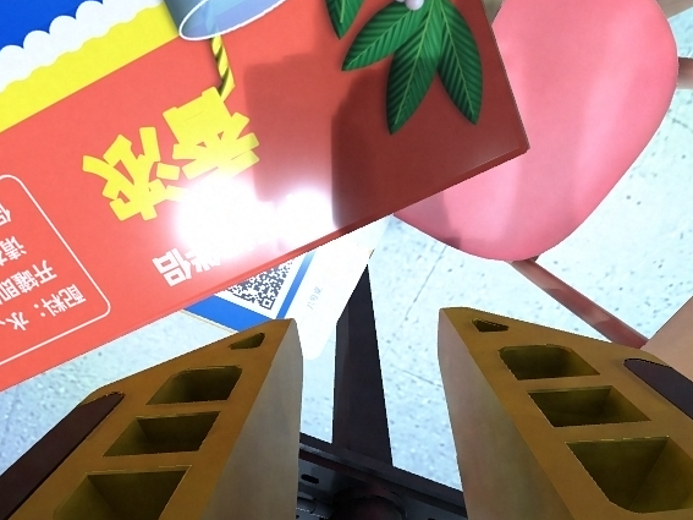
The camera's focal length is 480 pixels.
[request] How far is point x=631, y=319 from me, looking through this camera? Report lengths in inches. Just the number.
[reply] 46.0
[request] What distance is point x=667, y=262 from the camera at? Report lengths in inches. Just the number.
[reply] 44.0
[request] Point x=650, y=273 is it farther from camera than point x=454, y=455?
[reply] no
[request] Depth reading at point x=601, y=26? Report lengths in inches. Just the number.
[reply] 21.7
